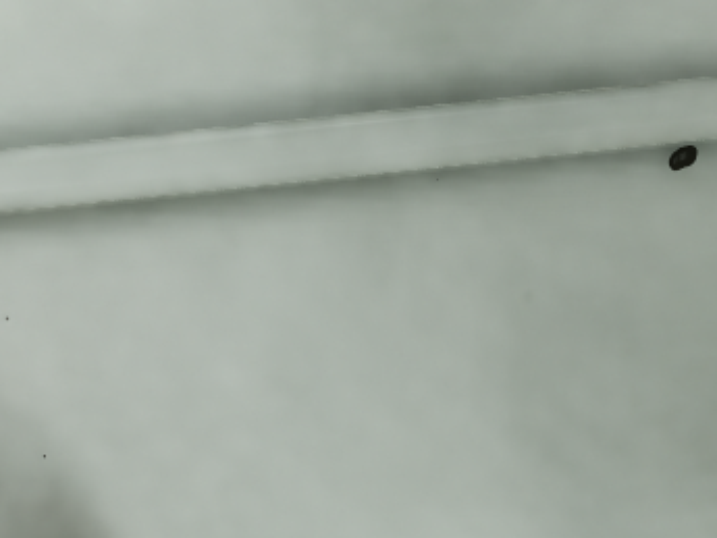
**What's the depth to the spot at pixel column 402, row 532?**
30.1 cm

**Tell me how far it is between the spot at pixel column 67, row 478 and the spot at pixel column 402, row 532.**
8.2 cm

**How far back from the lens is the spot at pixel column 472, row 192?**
28.2 cm

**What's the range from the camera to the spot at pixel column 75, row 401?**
29.5 cm

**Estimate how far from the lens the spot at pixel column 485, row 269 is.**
28.6 cm

